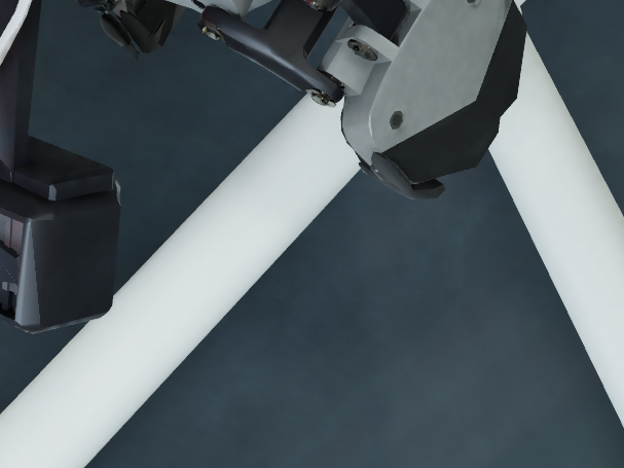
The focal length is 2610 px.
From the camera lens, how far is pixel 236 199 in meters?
0.744

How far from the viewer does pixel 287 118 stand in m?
0.764

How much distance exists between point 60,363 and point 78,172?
0.343 ft

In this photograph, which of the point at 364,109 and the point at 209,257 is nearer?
the point at 364,109

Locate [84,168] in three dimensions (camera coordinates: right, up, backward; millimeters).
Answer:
(-55, 16, -629)

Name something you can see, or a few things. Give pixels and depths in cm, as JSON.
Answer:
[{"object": "white leg segment", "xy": [279, 177], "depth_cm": 74.9}]

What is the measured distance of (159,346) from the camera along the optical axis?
0.722 meters

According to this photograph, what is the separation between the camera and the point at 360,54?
0.670m

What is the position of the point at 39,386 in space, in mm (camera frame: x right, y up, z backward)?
(-74, -42, -712)

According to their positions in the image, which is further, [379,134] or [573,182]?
[573,182]

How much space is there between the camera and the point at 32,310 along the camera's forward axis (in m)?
0.621

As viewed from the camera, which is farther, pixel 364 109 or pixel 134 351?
pixel 134 351

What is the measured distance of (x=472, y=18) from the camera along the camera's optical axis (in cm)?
68.7

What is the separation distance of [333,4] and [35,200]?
0.093 m

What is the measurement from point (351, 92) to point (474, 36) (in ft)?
0.124

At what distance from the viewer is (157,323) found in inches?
28.46

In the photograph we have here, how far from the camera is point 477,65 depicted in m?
0.694
